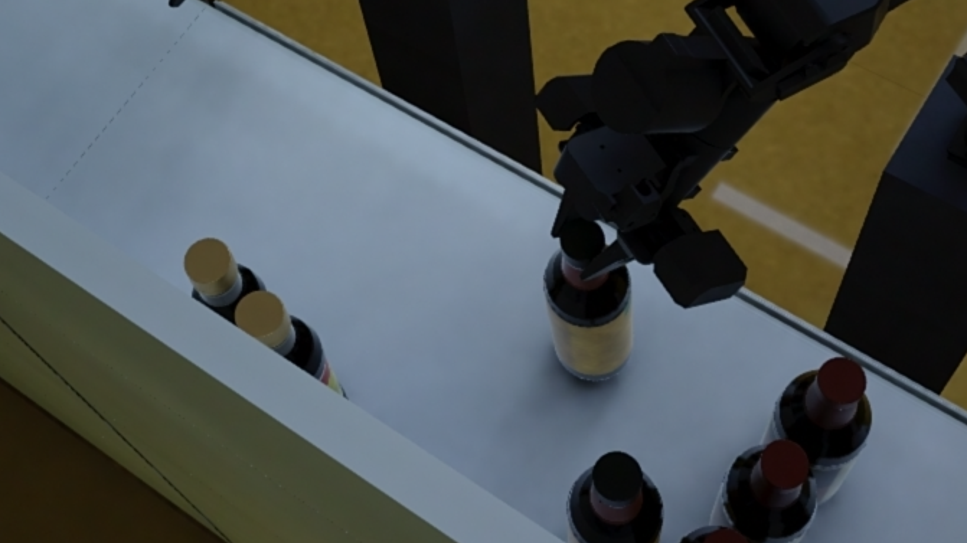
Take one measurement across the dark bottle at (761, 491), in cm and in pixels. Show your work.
True size ≈ 6.7 cm
Edges: (730, 464), (806, 530)
Size in pixels = √((806 - 730)² + (530 - 464)²) = 101 px
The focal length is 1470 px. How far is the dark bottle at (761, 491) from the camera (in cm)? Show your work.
Depth = focal length × true size / size in pixels = 1470 × 6.7 / 101 = 97.5 cm
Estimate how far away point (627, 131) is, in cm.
88.7
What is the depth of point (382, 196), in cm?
136.5
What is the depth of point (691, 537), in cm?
102.1
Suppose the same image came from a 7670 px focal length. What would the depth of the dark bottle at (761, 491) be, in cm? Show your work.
Depth = focal length × true size / size in pixels = 7670 × 6.7 / 101 = 508.8 cm
